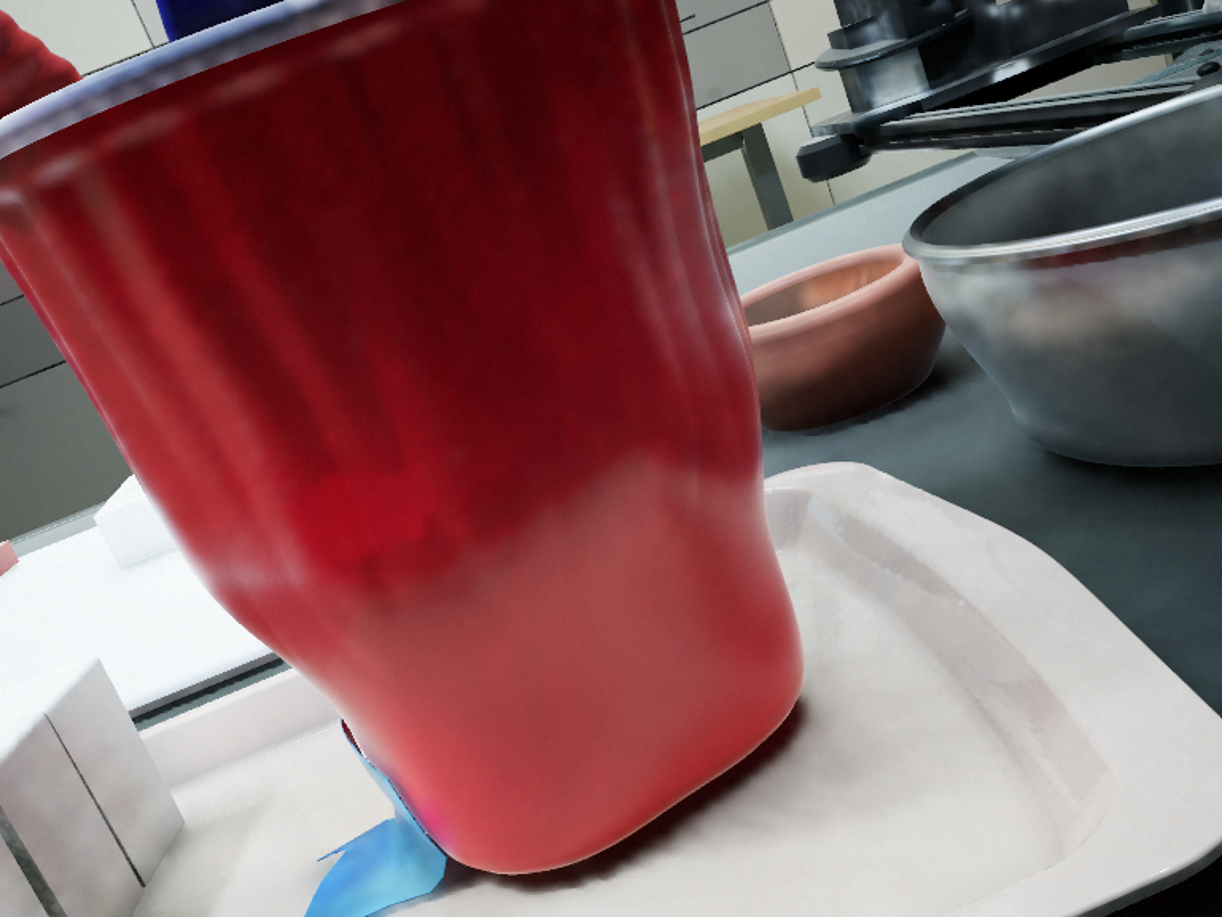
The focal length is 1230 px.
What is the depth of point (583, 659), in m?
0.15
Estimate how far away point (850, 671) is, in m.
0.19
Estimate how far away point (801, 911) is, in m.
0.14
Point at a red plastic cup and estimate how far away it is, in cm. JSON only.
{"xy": [492, 234], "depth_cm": 13.1}
